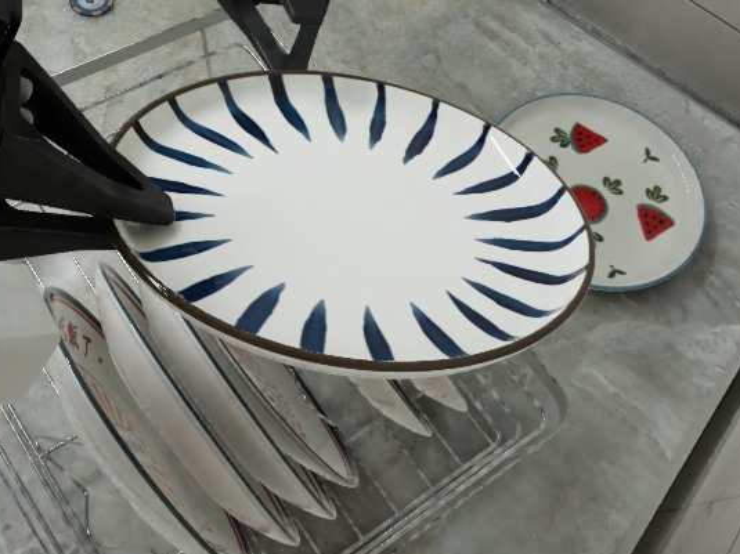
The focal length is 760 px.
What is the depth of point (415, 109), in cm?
38.6
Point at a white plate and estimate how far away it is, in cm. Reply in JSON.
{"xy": [465, 246], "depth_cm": 31.9}
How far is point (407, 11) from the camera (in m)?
0.753
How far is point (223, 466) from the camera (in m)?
0.356
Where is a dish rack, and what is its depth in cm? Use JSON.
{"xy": [544, 379], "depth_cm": 48.7}
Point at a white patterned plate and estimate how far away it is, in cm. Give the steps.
Pixel: (253, 457)
Edge pixels: (142, 306), (315, 515)
Span in pixels = √((315 − 142)² + (515 − 306)²) = 271 px
Physical span ≈ 14.6 cm
Distance = focal length × physical span ÷ span in pixels = 760 × 14.6 ÷ 271 = 40.9 cm
